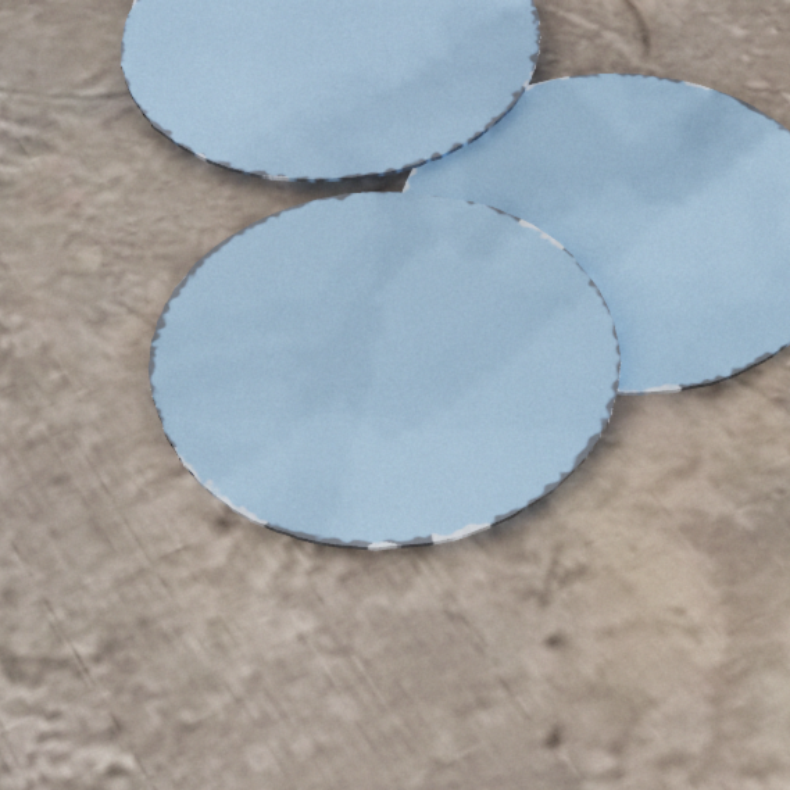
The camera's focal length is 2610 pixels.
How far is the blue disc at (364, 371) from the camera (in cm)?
65.3
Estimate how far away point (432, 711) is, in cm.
59.3
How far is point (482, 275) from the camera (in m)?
0.672
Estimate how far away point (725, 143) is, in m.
0.704
